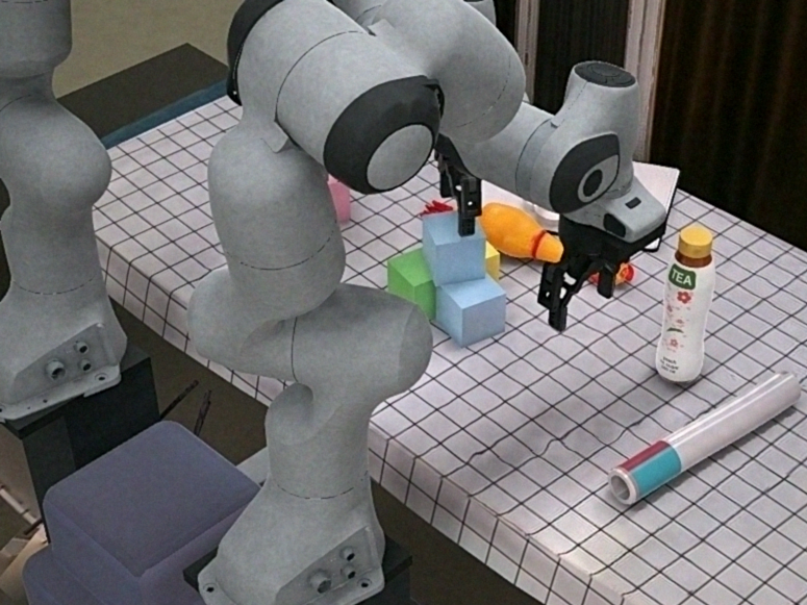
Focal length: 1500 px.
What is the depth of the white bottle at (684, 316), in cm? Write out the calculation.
Actual span ≈ 5.7 cm
Edge pixels: (663, 314), (707, 320)
Span in the image = √((707 - 663)² + (320 - 314)²) = 44 px
Depth = focal length × actual span / span in the image = 1500 × 5.7 / 44 = 194.3 cm
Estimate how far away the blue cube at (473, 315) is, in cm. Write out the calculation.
Actual span ≈ 8.6 cm
Edge pixels: (463, 282), (481, 341)
Span in the image = √((481 - 463)² + (341 - 282)²) = 62 px
Depth = focal length × actual span / span in the image = 1500 × 8.6 / 62 = 208.1 cm
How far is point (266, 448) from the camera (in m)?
2.901
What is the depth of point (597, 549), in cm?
180.2
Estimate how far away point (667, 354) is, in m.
1.997
